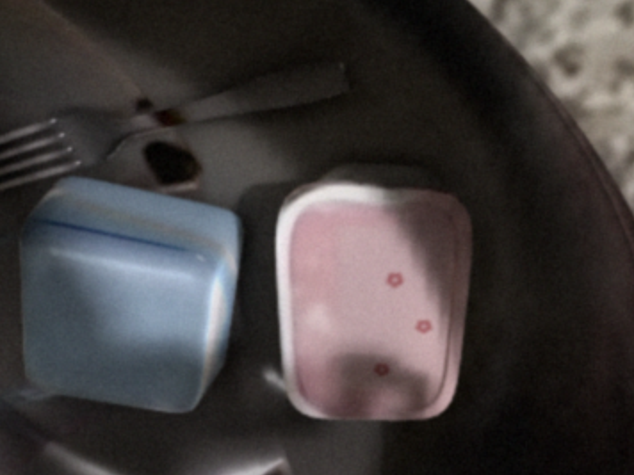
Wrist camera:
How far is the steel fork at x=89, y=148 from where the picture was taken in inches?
10.5 in.
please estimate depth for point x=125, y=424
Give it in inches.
13.4 in.
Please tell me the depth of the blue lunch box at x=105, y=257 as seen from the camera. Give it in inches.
9.8 in.
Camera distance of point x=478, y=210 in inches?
10.0 in.
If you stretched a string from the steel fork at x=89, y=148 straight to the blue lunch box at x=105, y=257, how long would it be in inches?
2.0 in.
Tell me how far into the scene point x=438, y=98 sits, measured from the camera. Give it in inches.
9.2 in.
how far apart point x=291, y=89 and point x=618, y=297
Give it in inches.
5.5 in.
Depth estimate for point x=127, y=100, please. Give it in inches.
10.2 in.
